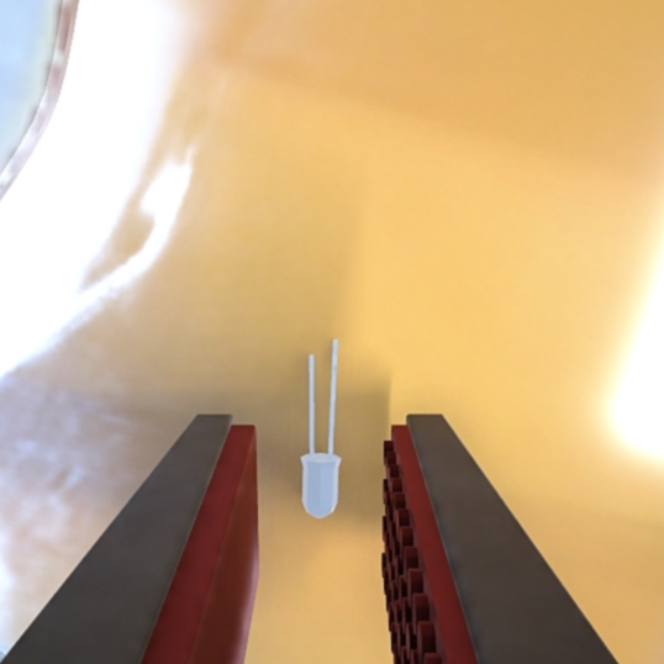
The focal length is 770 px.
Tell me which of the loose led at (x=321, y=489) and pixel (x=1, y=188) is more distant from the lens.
the loose led at (x=321, y=489)
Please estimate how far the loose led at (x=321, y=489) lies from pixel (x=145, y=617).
roughly 5.4cm
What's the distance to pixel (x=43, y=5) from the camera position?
roughly 7.7cm
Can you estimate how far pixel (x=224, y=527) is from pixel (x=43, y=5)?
roughly 5.4cm
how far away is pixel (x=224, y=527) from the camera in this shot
roughly 6.9cm
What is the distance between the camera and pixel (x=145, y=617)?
roughly 5.3cm
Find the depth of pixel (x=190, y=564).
roughly 6.2cm
